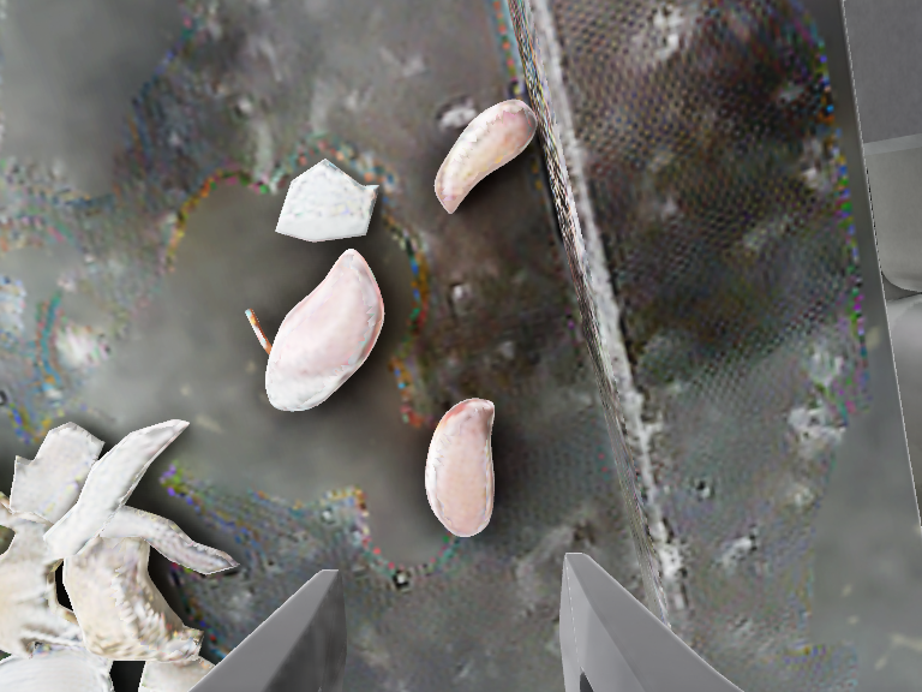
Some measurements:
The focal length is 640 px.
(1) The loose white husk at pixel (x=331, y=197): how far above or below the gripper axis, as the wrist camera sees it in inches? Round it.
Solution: 2 in up
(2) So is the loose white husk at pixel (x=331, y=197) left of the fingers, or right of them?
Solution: left
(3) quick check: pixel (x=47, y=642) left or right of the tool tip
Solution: left
